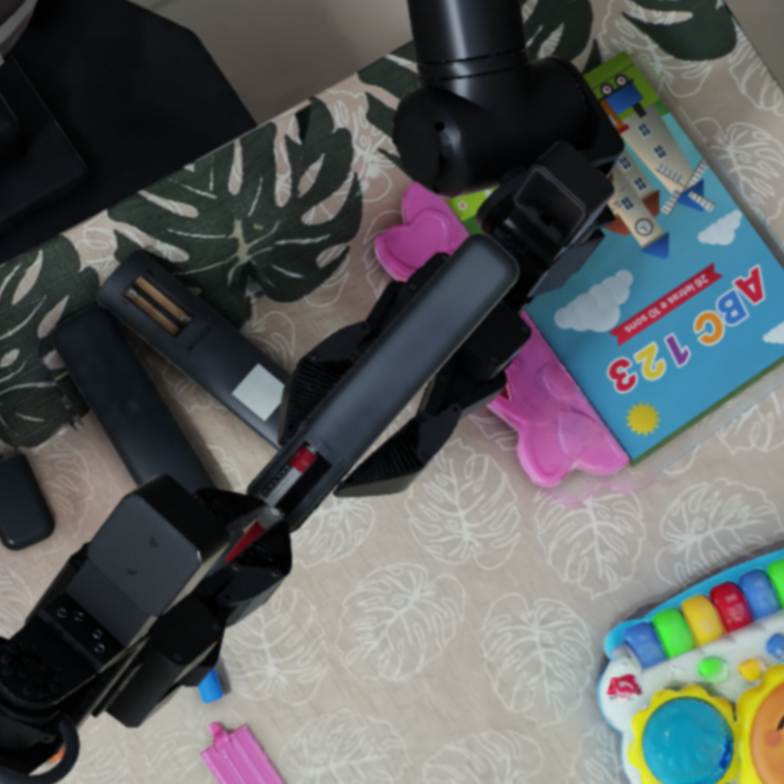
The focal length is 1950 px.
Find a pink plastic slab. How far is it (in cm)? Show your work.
Location: (233, 762)
Edge pixels: (217, 781), (264, 749)
Span in pixels = √((264 − 217)² + (781 − 749)²) = 57 px
True span ≈ 3.8 cm
Distance = focal length × true span / span in pixels = 1950 × 3.8 / 57 = 130.0 cm
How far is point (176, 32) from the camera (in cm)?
192.0
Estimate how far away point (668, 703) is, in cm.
131.4
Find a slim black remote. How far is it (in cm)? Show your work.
Location: (482, 284)
Edge pixels: (360, 358), (410, 401)
Span in pixels = √((410 − 360)² + (401 − 358)²) = 66 px
True span ≈ 3.8 cm
Distance = focal length × true span / span in pixels = 1950 × 3.8 / 66 = 112.3 cm
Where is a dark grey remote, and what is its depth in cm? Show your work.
Location: (99, 345)
Edge pixels: (94, 416), (153, 381)
Span in pixels = √((153 − 94)² + (416 − 381)²) = 69 px
True span ≈ 4.7 cm
Distance = focal length × true span / span in pixels = 1950 × 4.7 / 69 = 132.8 cm
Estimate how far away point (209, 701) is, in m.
1.325
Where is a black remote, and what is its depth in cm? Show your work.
Location: (238, 391)
Edge pixels: (184, 374), (227, 322)
Span in pixels = √((227 − 184)² + (374 − 322)²) = 67 px
True span ≈ 4.8 cm
Distance = focal length × true span / span in pixels = 1950 × 4.8 / 67 = 139.7 cm
